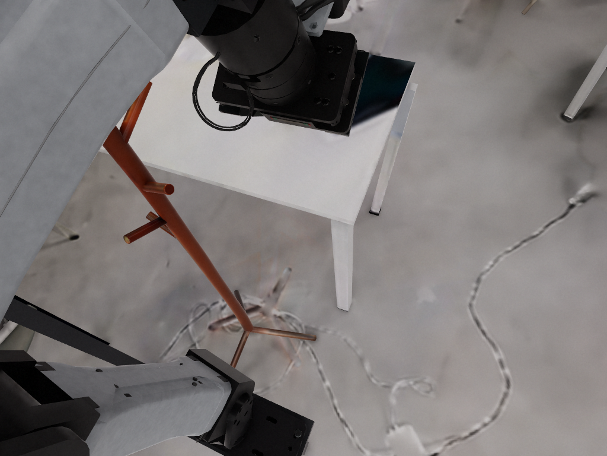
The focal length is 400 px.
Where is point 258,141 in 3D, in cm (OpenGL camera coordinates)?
(-12.8, 24.3, -111.6)

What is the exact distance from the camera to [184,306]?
1.683 metres

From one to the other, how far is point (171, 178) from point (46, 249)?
66.8cm

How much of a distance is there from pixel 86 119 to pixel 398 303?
5.169 ft

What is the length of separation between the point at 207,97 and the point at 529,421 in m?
1.515

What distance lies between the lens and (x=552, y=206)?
1.769 m

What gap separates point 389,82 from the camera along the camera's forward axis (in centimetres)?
118.7

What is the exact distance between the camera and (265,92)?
0.270 m

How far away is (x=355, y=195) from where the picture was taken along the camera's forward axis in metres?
0.995

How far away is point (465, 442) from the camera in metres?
1.342

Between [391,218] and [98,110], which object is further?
[391,218]

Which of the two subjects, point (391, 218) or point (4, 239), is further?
point (391, 218)

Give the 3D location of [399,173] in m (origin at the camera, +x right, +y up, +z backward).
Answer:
(0.468, 0.268, -1.936)

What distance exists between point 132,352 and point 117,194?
84.0 cm

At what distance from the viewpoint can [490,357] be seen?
1.472 metres

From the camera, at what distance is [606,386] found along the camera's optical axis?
1.390 metres

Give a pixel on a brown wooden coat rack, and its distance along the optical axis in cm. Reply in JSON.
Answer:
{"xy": [143, 182], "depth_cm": 67.9}

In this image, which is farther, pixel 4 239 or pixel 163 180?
pixel 163 180
